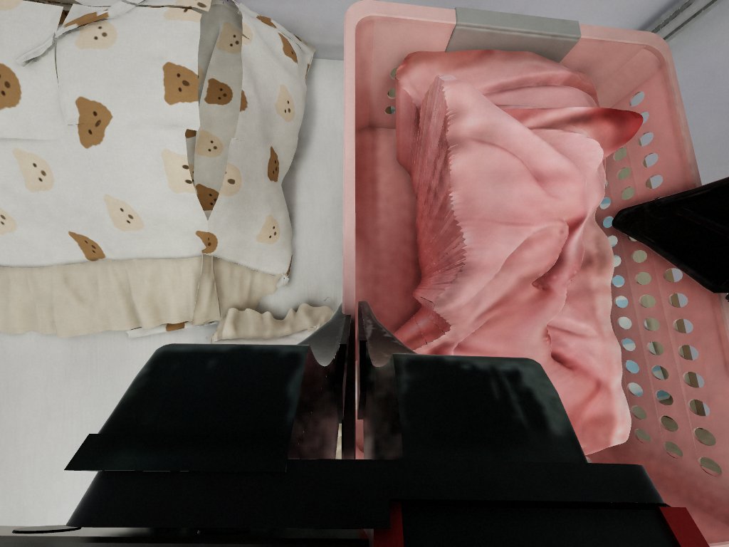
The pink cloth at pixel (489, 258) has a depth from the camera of 8.6 cm.
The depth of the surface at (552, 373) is 14.5 cm.
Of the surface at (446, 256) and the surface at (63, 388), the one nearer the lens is the surface at (446, 256).
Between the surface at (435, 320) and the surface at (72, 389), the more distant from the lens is the surface at (72, 389).
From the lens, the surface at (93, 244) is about 27.6 cm away.
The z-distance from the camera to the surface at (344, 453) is 10.7 cm.
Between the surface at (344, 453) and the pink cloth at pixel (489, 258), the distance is 9.9 cm.
